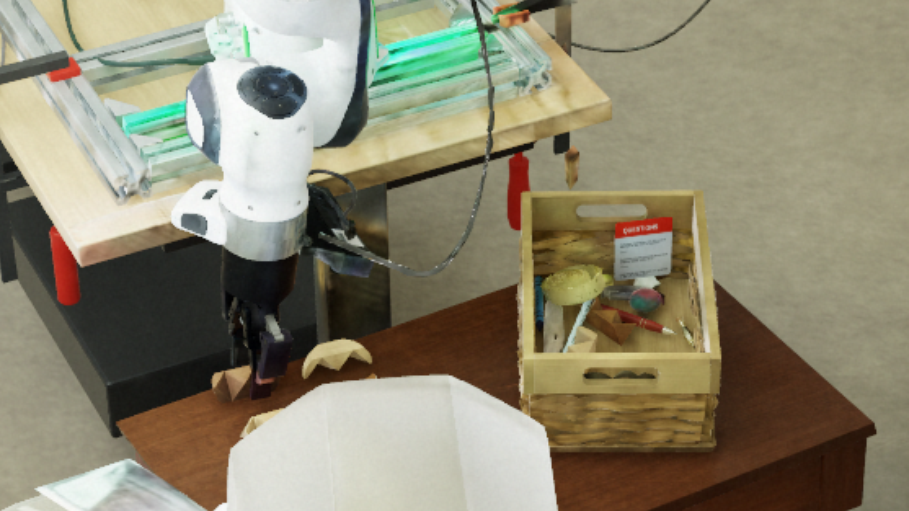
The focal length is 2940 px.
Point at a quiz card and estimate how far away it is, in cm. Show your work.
Location: (650, 240)
Edges: (615, 248), (670, 248)
Apparent size = 670 - 615 = 55 px
Actual size: about 6.1 cm
Distance = focal length * actual size / apparent size = 2940 * 6.1 / 55 = 326.1 cm
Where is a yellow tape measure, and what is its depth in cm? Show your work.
Location: (575, 281)
Edges: (545, 295), (602, 276)
Apparent size = sqrt((602 - 545)^2 + (295 - 276)^2) = 60 px
Actual size: about 6.4 cm
Distance = focal length * actual size / apparent size = 2940 * 6.4 / 60 = 313.6 cm
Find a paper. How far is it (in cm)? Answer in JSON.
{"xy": [115, 492], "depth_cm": 271.5}
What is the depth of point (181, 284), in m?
3.82
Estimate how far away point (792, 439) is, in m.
2.95
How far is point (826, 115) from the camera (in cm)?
447.0
